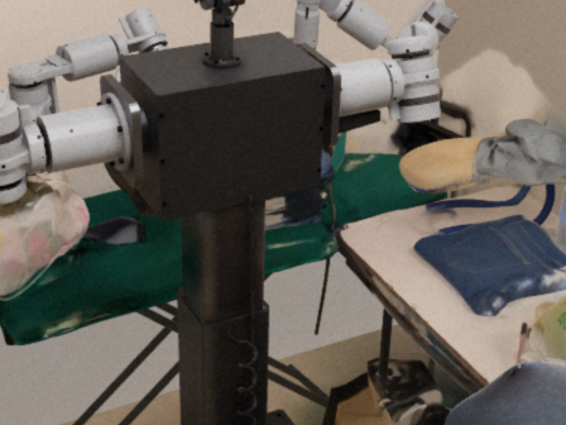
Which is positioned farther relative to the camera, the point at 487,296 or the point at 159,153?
the point at 487,296

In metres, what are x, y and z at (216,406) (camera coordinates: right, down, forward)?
(-0.128, 0.374, 2.219)

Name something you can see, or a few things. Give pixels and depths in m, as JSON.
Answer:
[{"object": "blue jeans", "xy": [516, 242], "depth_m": 2.570}, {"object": "tan sleeve board", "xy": [451, 167], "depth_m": 2.623}, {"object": "grey crumpled cloth", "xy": [565, 160], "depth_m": 2.596}]

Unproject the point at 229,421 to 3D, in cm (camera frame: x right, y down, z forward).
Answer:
(-10.5, 40.9, 225.4)

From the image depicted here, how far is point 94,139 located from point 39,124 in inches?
3.51

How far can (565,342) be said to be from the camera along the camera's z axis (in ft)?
7.059

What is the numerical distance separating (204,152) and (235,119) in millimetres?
76

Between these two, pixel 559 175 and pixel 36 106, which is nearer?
pixel 36 106

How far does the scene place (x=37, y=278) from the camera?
8.138 ft

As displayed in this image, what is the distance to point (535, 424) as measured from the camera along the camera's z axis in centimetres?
175.5

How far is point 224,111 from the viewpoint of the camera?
6.202ft

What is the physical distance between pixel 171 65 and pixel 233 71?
106 mm

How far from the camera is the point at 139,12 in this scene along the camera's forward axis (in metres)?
2.246

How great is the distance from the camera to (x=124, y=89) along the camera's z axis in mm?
1881

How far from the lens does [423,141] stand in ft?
10.614

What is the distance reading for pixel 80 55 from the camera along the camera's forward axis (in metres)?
2.150

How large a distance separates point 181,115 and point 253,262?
36.8 centimetres

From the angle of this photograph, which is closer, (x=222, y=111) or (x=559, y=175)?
(x=222, y=111)
